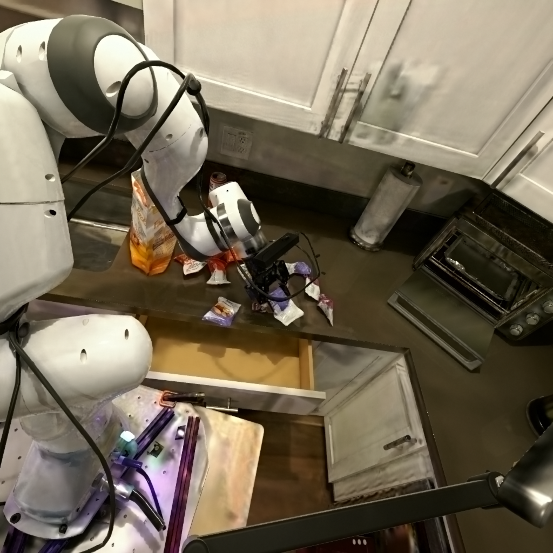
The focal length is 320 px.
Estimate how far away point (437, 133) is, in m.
0.81
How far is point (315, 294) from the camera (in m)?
1.04
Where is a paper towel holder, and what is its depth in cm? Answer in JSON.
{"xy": [371, 249], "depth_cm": 127.0}
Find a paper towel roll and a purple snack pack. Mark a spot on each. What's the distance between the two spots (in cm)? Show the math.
Paper towel roll: at (399, 193), depth ≈ 108.6 cm
Purple snack pack: at (227, 311), depth ≈ 90.5 cm
Gap in the image plane ≈ 68.3 cm
Depth gap = 108.6 - 90.5 = 18.1 cm
Total distance = sqrt(gap in the image plane^2 + depth gap^2) = sqrt(68.3^2 + 18.1^2) = 70.7 cm
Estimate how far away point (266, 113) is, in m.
0.77
